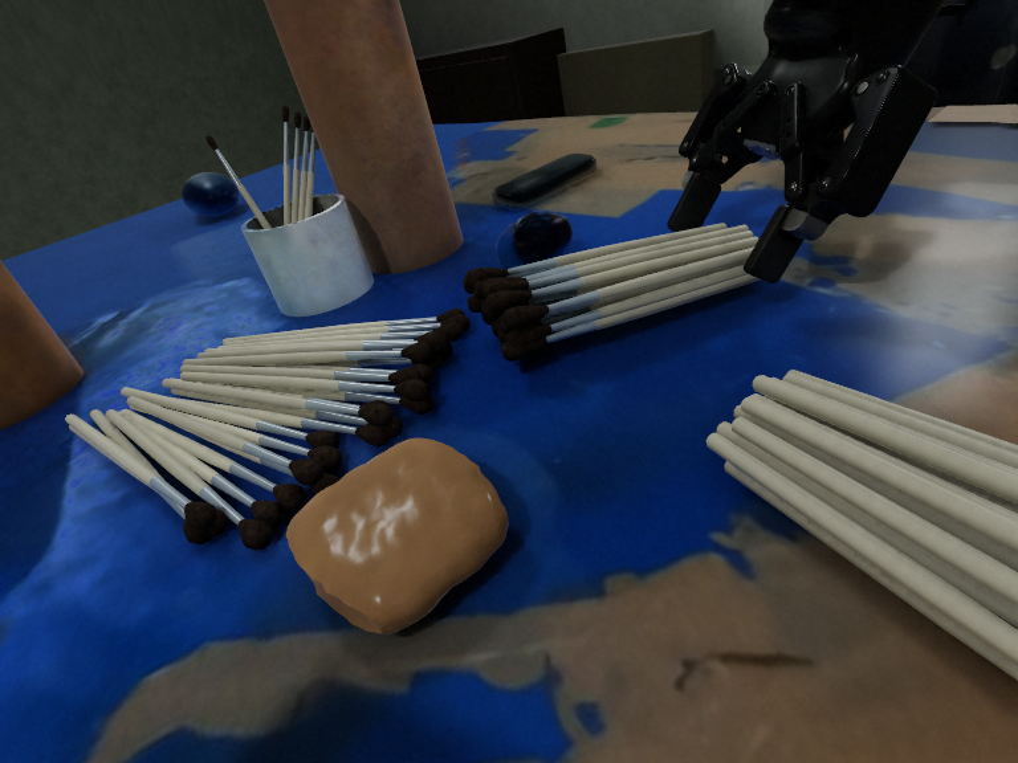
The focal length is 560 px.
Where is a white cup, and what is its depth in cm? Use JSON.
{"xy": [314, 260], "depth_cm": 42.7}
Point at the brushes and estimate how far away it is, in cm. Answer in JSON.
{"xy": [301, 205], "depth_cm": 46.5}
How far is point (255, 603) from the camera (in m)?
0.22
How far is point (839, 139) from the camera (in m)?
0.29
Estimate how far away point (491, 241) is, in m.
0.51
